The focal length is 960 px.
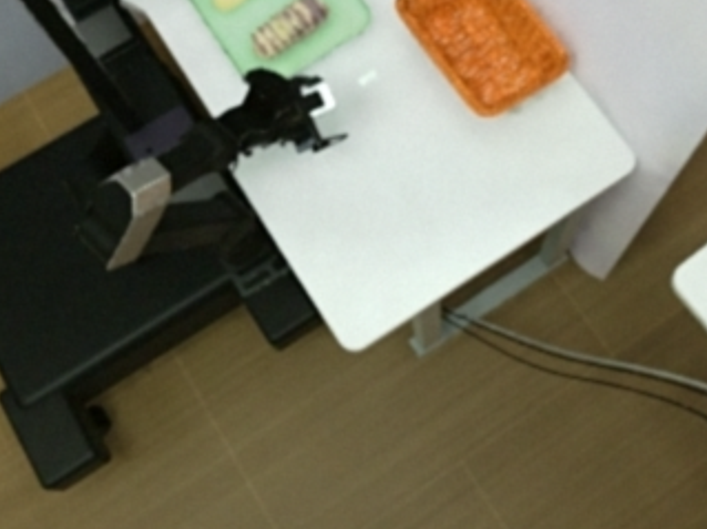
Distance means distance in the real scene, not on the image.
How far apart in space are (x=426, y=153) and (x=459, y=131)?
0.235ft

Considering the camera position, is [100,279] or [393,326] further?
[100,279]

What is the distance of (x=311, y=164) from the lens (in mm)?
1680

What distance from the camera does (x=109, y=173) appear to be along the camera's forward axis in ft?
6.91

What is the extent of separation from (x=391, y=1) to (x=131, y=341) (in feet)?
3.04

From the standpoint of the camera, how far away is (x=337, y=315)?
161.1 cm

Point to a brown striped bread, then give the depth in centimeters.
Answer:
(271, 38), 170.0 centimeters

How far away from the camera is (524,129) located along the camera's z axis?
166.1cm

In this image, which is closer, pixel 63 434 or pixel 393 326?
pixel 393 326

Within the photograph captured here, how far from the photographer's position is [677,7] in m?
1.24

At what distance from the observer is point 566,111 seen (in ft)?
5.45

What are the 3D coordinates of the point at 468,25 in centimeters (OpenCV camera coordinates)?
(20.9, -43.4, 170.5)

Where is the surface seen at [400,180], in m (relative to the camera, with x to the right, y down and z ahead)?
(0.081, -0.146, 1.658)

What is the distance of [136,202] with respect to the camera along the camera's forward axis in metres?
1.29

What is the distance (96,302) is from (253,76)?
0.94 meters

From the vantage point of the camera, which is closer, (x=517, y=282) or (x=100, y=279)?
(x=100, y=279)

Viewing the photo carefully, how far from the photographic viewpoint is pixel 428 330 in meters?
2.08

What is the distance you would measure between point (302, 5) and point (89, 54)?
0.38 m
